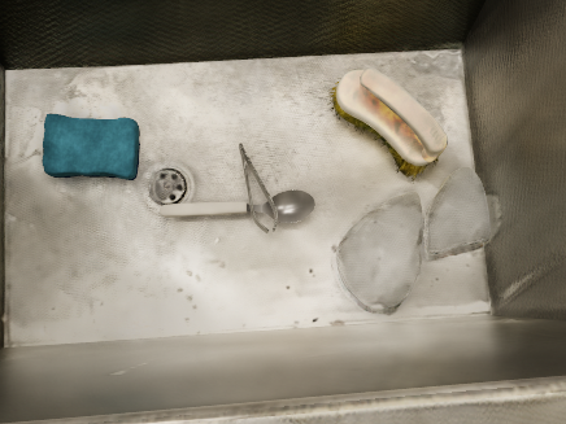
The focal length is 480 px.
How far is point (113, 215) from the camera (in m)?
0.579
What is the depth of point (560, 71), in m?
0.426
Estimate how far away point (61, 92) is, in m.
0.596
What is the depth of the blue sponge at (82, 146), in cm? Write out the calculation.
Physical size ≈ 11.0 cm
Endpoints: (43, 144), (139, 149)
Apparent size = √((139 − 43)² + (149 − 144)²) = 96 px
Depth = focal length × physical size / apparent size = 480 × 11.0 / 96 = 55.0 cm
